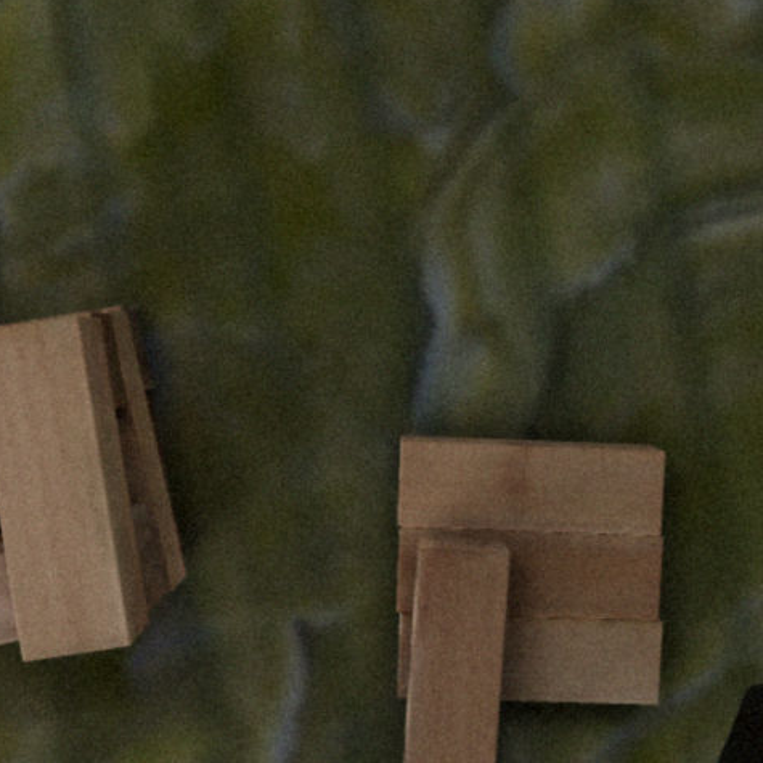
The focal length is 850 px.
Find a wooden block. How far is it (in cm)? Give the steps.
Position in the image: (73, 508)
Edges: (34, 321), (86, 651)
Apparent size = sqrt((86 - 34)^2 + (651 - 321)^2) = 334 px
Real size: about 7.4 cm
Depth = focal length * real size / apparent size = 850 * 7.4 / 334 = 18.8 cm
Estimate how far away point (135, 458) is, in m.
0.22
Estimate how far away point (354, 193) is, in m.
0.25
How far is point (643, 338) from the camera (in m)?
0.25
